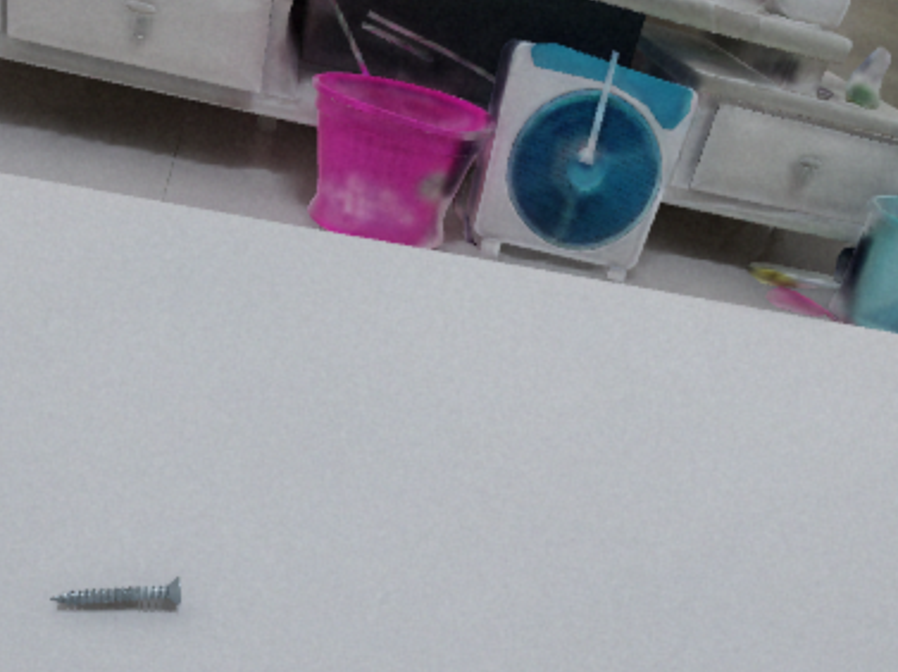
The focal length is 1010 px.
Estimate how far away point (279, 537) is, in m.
0.272
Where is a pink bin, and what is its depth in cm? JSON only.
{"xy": [429, 144], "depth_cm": 157.6}
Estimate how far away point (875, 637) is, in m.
0.306
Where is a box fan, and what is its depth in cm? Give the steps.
Pixel: (541, 177)
Edges: (542, 252), (604, 60)
Size in pixels = √((604 - 542)² + (252 - 60)²) = 202 px
Real size ≈ 33.5 cm
Distance from the camera = focal length · real size / size in pixels = 1010 · 33.5 / 202 = 167.5 cm
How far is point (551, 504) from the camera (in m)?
0.322
